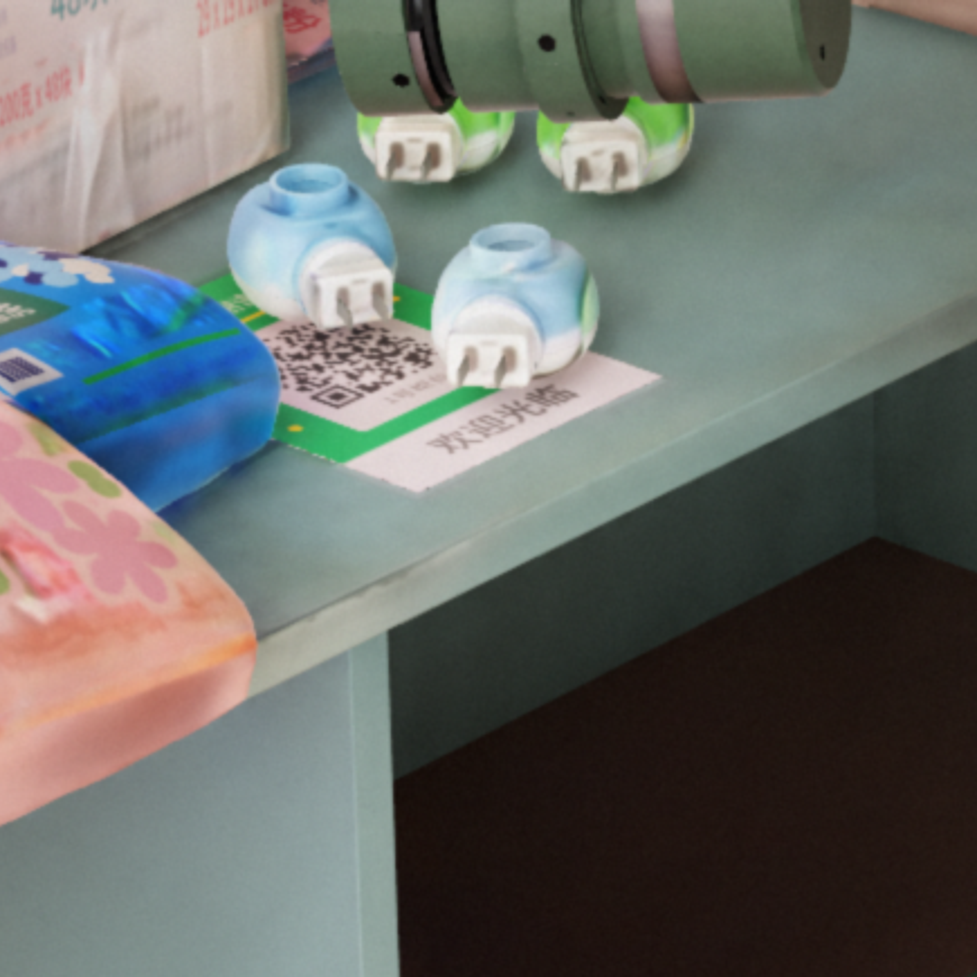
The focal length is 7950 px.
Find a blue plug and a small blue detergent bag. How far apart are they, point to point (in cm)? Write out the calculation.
Blue plug: at (531, 306), depth ≈ 263.3 cm
Small blue detergent bag: at (162, 407), depth ≈ 253.9 cm
Difference in the image plane ≈ 12.3 cm
Depth difference = 263.3 - 253.9 = 9.4 cm
Total distance = √(difference in the image plane² + depth difference²) = √(12.3² + 9.4²) = 15.5 cm
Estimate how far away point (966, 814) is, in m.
3.510
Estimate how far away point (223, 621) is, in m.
2.423
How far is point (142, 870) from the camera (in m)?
2.641
